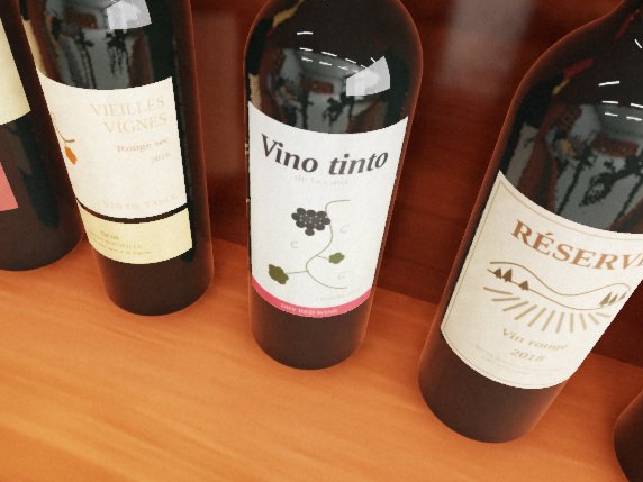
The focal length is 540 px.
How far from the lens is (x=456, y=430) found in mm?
303

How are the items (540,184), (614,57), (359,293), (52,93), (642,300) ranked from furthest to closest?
(642,300) > (359,293) > (52,93) > (540,184) > (614,57)

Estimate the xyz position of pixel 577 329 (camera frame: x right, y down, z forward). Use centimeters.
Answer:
(10.6, 3.7, 23.0)

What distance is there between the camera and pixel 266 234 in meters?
0.261

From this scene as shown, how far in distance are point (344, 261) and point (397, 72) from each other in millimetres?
95

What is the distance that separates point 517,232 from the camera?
211 mm

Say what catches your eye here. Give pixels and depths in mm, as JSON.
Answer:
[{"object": "dark wine bottle", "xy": [533, 239], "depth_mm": 207}]

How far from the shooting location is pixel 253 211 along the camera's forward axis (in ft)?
0.860

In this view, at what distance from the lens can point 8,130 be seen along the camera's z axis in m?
0.299

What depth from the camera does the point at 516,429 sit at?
292 millimetres

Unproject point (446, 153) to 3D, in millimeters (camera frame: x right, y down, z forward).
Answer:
(68, -47, 296)

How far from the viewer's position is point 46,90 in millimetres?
247

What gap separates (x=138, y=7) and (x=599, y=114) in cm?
17.7

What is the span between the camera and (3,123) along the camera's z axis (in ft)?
0.967

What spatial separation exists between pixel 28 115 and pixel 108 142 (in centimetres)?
8.9

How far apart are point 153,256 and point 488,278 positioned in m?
0.183

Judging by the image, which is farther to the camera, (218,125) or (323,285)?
(218,125)

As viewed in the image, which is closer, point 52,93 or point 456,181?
point 52,93
